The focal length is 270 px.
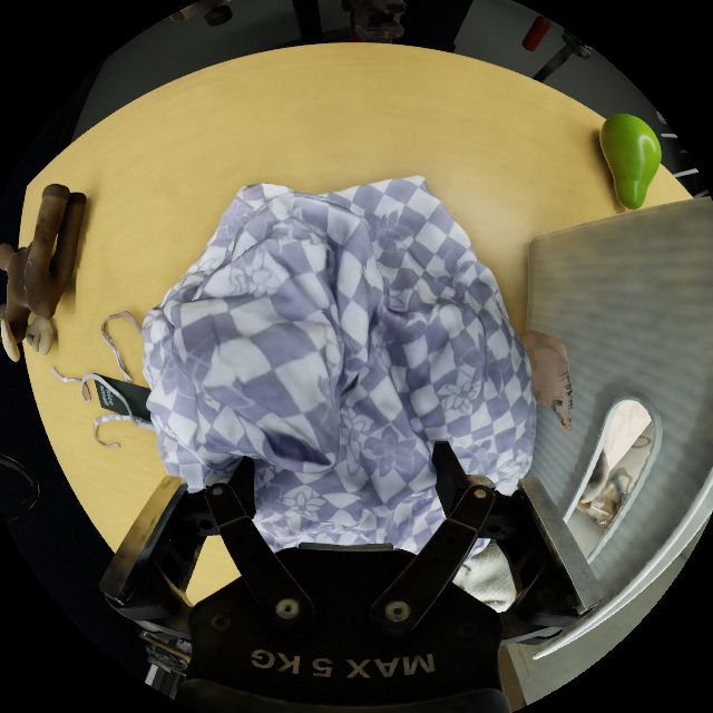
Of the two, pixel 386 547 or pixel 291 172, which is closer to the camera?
pixel 386 547

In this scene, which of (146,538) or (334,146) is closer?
(146,538)

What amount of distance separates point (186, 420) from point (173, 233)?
5.60 inches

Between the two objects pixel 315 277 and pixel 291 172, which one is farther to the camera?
pixel 291 172

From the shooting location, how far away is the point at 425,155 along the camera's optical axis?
0.467ft

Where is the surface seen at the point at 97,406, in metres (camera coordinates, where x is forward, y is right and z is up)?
(0.190, -0.280, -0.054)

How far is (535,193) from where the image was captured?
0.146 m

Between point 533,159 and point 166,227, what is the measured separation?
29.0 cm

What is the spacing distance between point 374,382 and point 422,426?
1.66 inches

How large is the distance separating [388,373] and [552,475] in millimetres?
129

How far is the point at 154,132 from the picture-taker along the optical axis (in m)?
0.125

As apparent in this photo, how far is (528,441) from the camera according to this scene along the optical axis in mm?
147

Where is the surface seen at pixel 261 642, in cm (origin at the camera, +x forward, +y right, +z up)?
(3.4, -2.3, -6.8)

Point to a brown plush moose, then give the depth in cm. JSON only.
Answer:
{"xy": [67, 273], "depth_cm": 14.0}

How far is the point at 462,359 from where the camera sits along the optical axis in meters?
0.127

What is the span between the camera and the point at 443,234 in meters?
0.143

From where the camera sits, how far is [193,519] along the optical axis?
7.8 cm

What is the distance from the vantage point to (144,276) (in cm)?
16.0
